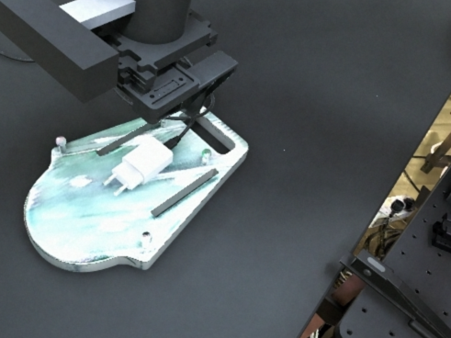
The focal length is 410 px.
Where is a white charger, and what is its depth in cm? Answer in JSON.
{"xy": [154, 159], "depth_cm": 47.5}
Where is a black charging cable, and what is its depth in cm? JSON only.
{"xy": [174, 143], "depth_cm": 51.0}
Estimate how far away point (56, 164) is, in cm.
48.4
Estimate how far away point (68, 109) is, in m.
0.574
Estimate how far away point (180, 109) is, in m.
0.317
